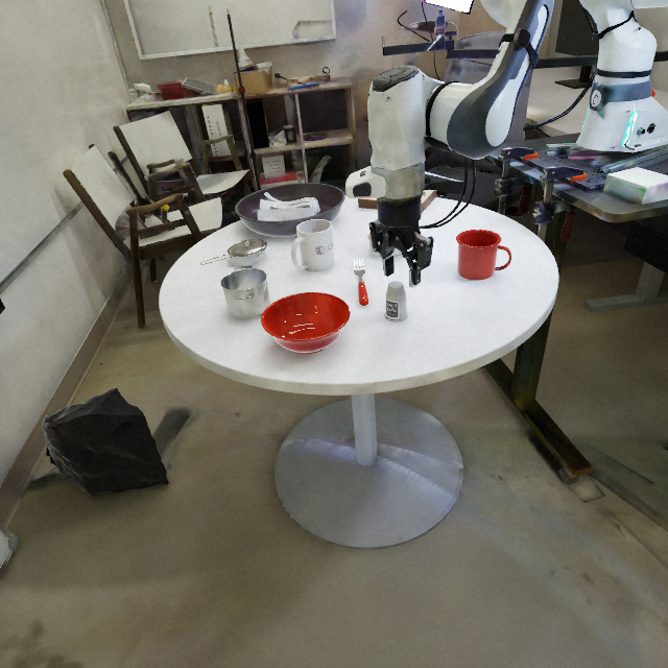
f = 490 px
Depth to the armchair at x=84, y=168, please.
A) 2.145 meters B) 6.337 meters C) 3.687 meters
A
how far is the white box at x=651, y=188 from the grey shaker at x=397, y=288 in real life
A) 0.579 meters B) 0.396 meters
A
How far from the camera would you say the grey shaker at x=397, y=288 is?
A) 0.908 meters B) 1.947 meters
A
